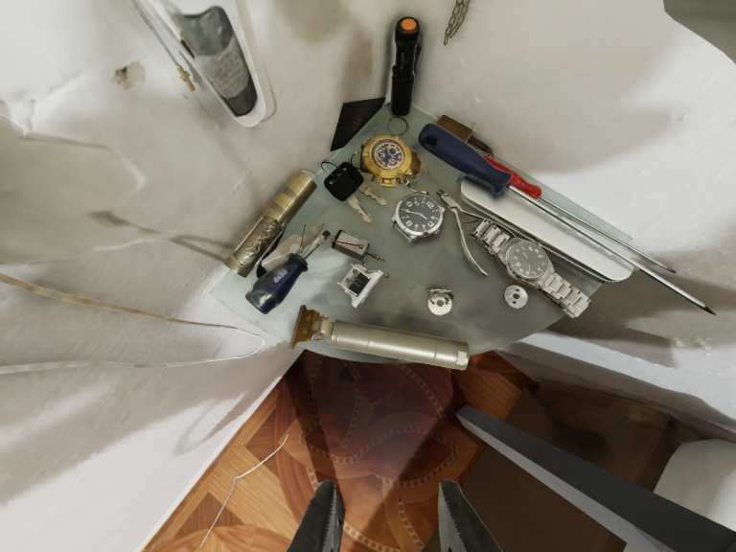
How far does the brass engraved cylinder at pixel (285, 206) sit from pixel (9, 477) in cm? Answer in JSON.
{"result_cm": 27.8}

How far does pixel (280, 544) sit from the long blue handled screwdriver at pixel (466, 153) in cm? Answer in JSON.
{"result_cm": 109.2}

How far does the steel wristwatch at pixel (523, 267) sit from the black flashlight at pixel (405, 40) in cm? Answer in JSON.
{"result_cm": 21.6}

